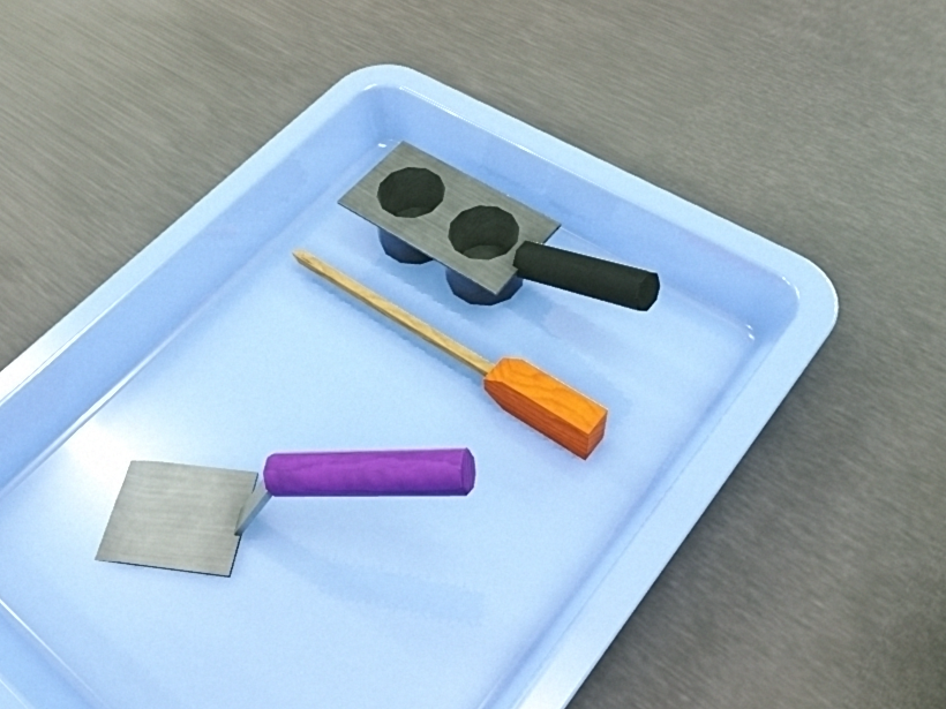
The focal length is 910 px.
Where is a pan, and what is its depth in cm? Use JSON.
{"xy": [423, 212], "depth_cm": 44.8}
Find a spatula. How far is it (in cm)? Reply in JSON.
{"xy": [162, 512], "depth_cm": 37.8}
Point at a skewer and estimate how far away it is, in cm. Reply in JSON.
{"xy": [518, 384], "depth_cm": 37.2}
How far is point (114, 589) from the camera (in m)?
0.365
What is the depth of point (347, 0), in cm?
55.0
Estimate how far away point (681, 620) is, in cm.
34.2
